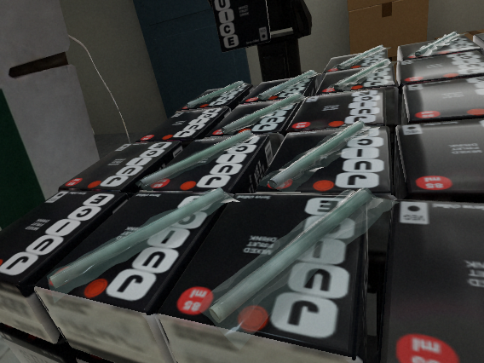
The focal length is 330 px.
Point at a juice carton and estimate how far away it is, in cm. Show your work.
Pixel: (235, 19)
Edge pixels: (213, 15), (266, 4)
Apparent size = sqrt((266 - 213)^2 + (15 - 4)^2) = 54 px
Actual size: about 4.8 cm
Depth = focal length * actual size / apparent size = 330 * 4.8 / 54 = 29.3 cm
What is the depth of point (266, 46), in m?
0.454
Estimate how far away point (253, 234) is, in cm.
10.4
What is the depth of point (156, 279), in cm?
9.8
